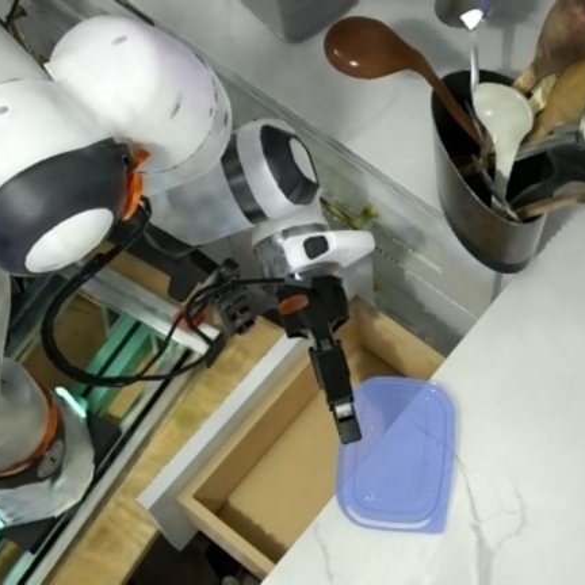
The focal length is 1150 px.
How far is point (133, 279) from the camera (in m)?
1.522
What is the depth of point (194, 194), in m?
1.139
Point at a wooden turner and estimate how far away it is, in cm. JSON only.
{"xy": [562, 38], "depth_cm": 115.0}
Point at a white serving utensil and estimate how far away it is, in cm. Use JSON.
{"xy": [499, 115], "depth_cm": 122.2}
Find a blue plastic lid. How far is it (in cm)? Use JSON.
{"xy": [427, 473], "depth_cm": 119.2}
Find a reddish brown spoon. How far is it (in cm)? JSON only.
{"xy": [345, 46], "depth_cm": 117.2}
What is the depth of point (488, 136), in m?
1.283
